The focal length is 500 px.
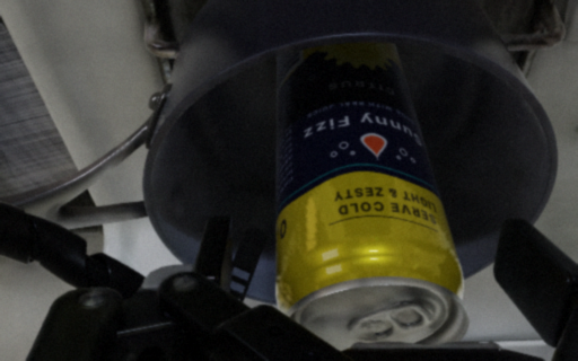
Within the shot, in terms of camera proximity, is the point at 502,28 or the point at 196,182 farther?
the point at 502,28

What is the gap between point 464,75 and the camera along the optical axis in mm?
254

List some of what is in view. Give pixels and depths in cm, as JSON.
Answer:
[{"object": "grate", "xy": [536, 36], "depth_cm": 24.7}]

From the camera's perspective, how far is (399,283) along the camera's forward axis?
0.12m

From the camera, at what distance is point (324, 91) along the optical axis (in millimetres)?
179

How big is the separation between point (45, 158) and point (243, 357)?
0.56m

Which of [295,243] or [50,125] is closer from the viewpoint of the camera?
[295,243]

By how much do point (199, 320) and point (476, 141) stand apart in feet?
0.69

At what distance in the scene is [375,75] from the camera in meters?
0.18

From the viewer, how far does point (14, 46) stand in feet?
1.53

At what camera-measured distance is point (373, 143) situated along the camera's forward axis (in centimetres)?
15.7

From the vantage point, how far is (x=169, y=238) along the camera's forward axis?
0.22m

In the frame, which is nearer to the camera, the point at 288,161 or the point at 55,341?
the point at 55,341

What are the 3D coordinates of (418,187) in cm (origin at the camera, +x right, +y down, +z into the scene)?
(3.9, 0.2, 15.0)

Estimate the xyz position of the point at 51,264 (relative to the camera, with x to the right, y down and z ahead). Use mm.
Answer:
(-59, 21, 125)

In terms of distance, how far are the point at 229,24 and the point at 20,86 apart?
1.337 ft

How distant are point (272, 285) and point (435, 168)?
0.381 feet

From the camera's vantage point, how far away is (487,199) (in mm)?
248
